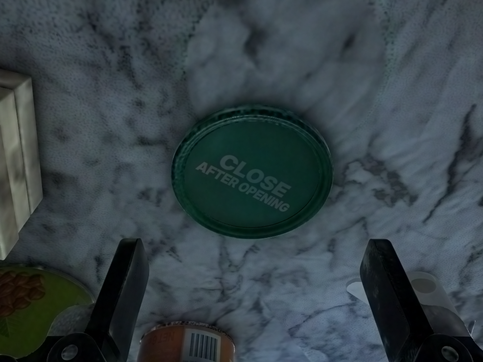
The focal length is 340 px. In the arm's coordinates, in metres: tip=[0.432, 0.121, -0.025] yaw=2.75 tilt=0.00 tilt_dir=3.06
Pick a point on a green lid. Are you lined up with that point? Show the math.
Green lid: at (274, 170)
Spot straight below the gripper: (249, 165)
Gap right in the picture ≈ 0.014 m
Gap up in the picture ≈ -0.004 m
Picture right, in the arm's axes = (cos(yaw), sin(yaw)) = (cos(2.75), sin(2.75)) = (-0.924, 0.382)
Picture up, in the arm's axes = (-sin(yaw), cos(yaw)) = (-0.382, -0.924)
Move = gap right * picture right + gap up * picture up = 0.014 * (-0.924, 0.382) + (-0.004) * (-0.382, -0.924) = (-0.011, 0.009) m
New position = tip + move = (0.432, 0.121) + (-0.011, 0.009) = (0.421, 0.130) m
Distance to move = sqrt((-0.011)^2 + 0.009^2) = 0.014 m
Lined up (within 0.02 m)? 0.014 < 0.02, so yes
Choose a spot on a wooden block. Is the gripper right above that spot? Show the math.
Wooden block: at (29, 145)
Spot straight below the gripper: (249, 165)
Gap right in the picture ≈ -0.108 m
Gap up in the picture ≈ 0.015 m
Picture right, in the arm's axes = (cos(yaw), sin(yaw)) = (cos(2.75), sin(2.75)) = (-0.924, 0.382)
Picture up, in the arm's axes = (-sin(yaw), cos(yaw)) = (-0.382, -0.924)
Move = gap right * picture right + gap up * picture up = -0.108 * (-0.924, 0.382) + 0.015 * (-0.382, -0.924) = (0.094, -0.055) m
New position = tip + move = (0.432, 0.121) + (0.094, -0.055) = (0.526, 0.066) m
Distance to move = sqrt(0.094^2 + (-0.055)^2) = 0.109 m
Lined up (within 0.02 m)? 0.109 >= 0.02, so no
